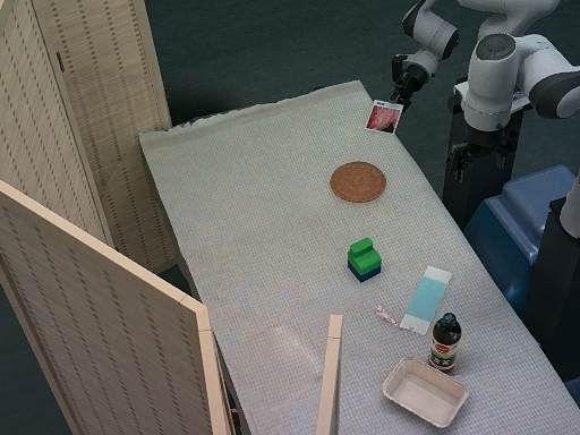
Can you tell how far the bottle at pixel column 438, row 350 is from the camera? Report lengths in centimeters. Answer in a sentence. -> The z-distance from the camera to the bottle at pixel column 438, row 350 is 204cm.
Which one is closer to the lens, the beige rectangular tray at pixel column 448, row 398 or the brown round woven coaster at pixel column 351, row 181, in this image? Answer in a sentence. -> Looking at the beige rectangular tray at pixel column 448, row 398 and the brown round woven coaster at pixel column 351, row 181, the camera sits closer to the beige rectangular tray.
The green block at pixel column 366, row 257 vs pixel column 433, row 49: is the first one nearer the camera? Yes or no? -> Yes.
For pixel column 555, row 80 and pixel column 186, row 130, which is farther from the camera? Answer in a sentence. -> Checking pixel column 555, row 80 against pixel column 186, row 130, the farther from the camera turns out to be pixel column 186, row 130.
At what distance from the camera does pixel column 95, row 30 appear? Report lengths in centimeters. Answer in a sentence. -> The camera's distance to pixel column 95, row 30 comes out to 239cm.
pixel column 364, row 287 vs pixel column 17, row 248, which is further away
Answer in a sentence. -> Between pixel column 364, row 287 and pixel column 17, row 248, the greater distance from the camera belongs to pixel column 364, row 287.
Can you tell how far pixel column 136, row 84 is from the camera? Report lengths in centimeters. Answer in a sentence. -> Pixel column 136, row 84 appears at a camera distance of 259cm.
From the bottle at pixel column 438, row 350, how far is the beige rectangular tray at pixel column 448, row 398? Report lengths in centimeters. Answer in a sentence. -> The bottle at pixel column 438, row 350 and the beige rectangular tray at pixel column 448, row 398 sit about 12cm from each other.
